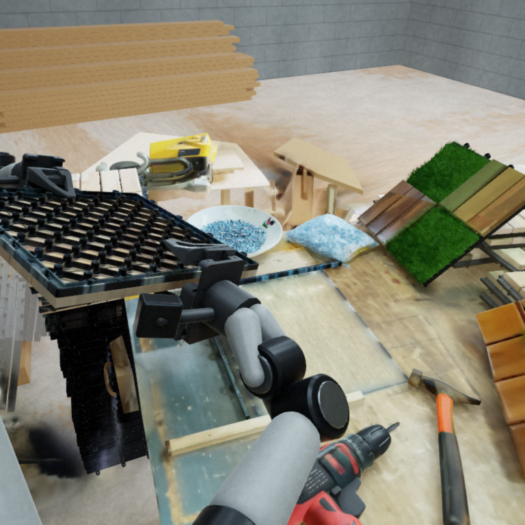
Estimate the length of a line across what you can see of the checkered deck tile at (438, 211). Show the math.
Actual size ≈ 29.9 cm
Edges: (389, 252), (501, 162)
Size in the image = √((501 - 389)² + (252 - 162)²) = 144 px
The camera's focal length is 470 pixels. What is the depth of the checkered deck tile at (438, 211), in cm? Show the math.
Depth = focal length × actual size / size in the image = 470 × 29.9 / 144 = 97.6 cm
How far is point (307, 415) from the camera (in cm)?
44.3
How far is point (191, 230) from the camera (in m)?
0.753
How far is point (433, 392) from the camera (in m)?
0.736
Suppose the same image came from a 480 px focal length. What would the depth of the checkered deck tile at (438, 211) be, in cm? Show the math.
Depth = focal length × actual size / size in the image = 480 × 29.9 / 144 = 99.7 cm
